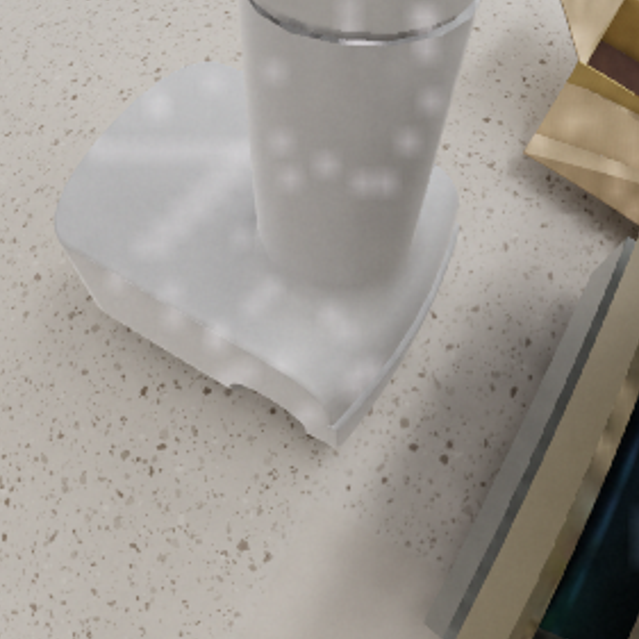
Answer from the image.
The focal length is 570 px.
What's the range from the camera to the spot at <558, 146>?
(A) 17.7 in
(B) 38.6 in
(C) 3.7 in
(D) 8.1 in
(B) 38.6 in

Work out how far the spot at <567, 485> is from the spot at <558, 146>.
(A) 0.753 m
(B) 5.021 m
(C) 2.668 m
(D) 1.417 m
(A) 0.753 m

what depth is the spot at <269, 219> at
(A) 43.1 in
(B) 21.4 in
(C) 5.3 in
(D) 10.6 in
(B) 21.4 in

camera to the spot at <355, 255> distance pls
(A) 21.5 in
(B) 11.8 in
(A) 21.5 in

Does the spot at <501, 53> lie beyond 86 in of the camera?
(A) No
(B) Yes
(A) No

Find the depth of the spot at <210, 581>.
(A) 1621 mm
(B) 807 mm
(B) 807 mm

